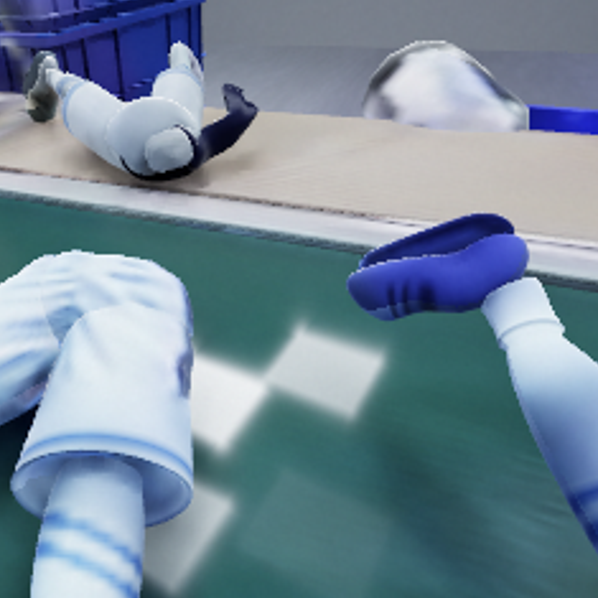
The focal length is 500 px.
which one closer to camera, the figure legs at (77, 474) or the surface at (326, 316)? The figure legs at (77, 474)
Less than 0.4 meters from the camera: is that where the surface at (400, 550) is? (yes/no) Yes
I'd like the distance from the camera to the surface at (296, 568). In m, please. 0.201 meters
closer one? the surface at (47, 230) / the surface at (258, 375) The surface at (258, 375)
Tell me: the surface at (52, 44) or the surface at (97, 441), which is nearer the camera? The surface at (97, 441)
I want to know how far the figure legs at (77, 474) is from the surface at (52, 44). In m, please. 0.865 meters
